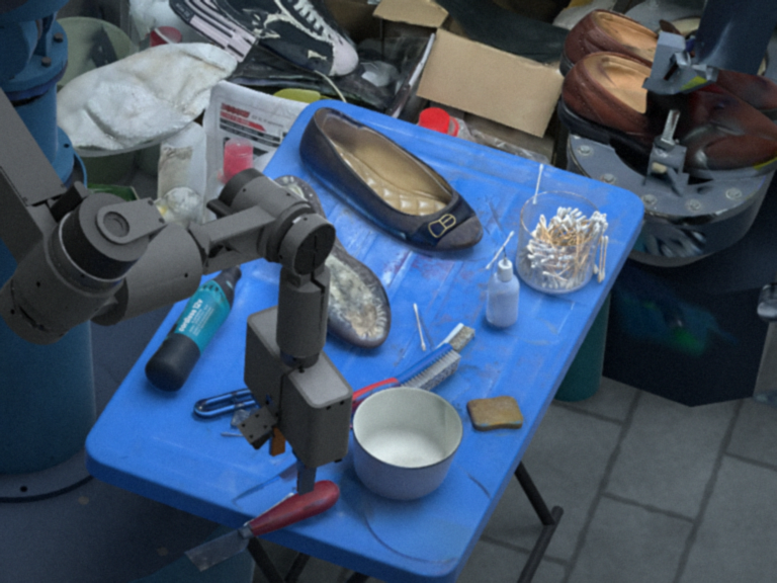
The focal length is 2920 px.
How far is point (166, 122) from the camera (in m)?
3.72
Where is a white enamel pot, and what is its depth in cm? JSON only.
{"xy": [395, 425], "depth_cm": 303.0}
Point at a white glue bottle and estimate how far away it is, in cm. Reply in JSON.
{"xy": [507, 314], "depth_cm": 314.9}
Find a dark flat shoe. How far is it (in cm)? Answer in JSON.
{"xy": [359, 168], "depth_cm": 332.6}
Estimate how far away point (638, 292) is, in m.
3.71
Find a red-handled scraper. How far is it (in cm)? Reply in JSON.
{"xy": [207, 552], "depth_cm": 290.5}
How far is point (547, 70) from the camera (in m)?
3.81
